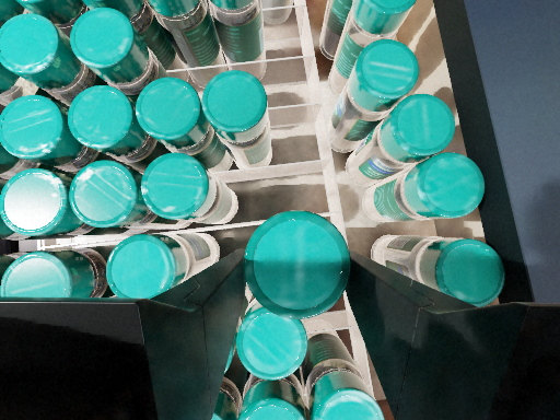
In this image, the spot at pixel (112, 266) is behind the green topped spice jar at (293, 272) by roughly 0.052 meters.
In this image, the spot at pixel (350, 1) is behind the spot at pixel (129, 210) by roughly 0.059 meters.
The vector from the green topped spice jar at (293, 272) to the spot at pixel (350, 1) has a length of 0.236 meters.
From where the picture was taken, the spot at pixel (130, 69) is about 0.170 meters away.
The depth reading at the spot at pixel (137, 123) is 0.163 meters.
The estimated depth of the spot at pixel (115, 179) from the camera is 0.152 meters.
